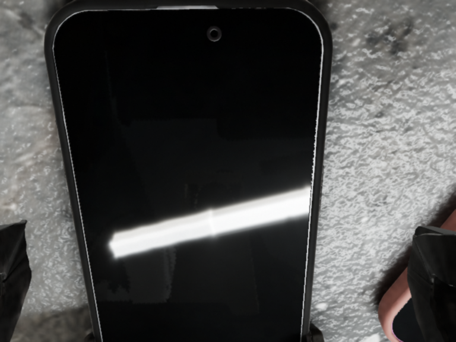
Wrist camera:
Query: pointing line of jaws within 2 inches of the pink phone case located at (x=389, y=310)
A: No
B: Yes
Result: A
Query: pointing line of jaws within 1 inch of the spot at pixel (x=450, y=116)
A: No
B: Yes
Result: A
Query: pointing line of jaws within 0.4 inches of the black phone located at (x=146, y=153)
A: No
B: Yes
Result: A
